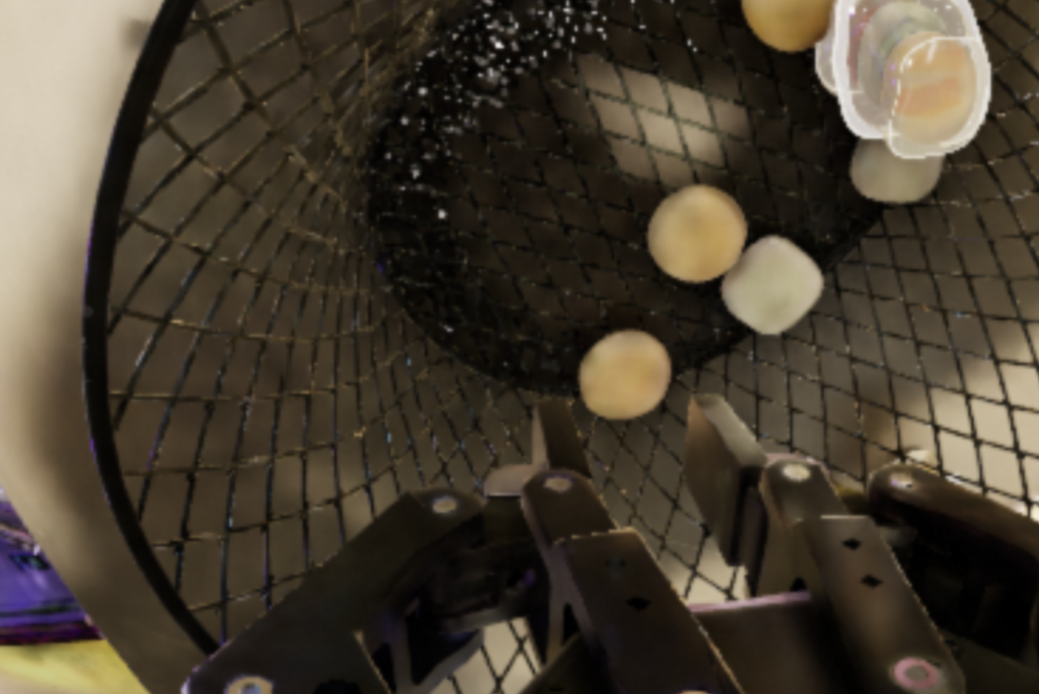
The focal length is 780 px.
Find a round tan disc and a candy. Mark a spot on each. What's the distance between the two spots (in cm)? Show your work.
Round tan disc: pixel (683, 228), depth ~ 17.5 cm
Candy: pixel (638, 380), depth ~ 19.8 cm
Difference across the image ~ 3.7 cm
Depth difference = 19.8 - 17.5 = 2.3 cm
Total distance = sqrt(difference across the image**2 + depth difference**2) = sqrt(3.7**2 + 2.3**2) = 4.4 cm
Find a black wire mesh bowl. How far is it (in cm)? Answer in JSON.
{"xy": [94, 344], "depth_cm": 7.9}
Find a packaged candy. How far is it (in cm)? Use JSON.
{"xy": [898, 92], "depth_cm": 13.3}
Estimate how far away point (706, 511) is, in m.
0.155
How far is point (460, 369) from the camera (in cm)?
21.1
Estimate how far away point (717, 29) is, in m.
0.163
